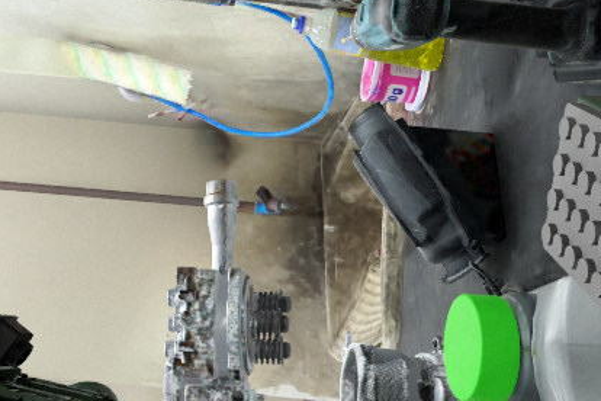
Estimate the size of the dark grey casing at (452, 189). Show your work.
Actual size ≈ 16.8 cm
Opposite edges: (398, 119), (496, 245)
Apparent size = √((496 - 398)² + (245 - 119)²) = 160 px
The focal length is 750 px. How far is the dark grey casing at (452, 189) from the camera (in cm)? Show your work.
Distance = focal length · actual size / apparent size = 750 · 16.8 / 160 = 78.8 cm
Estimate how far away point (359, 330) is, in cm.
142.1
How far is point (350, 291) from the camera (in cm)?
163.8
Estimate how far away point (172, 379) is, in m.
0.430
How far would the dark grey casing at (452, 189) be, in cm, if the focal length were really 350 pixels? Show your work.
Distance = focal length · actual size / apparent size = 350 · 16.8 / 160 = 36.8 cm
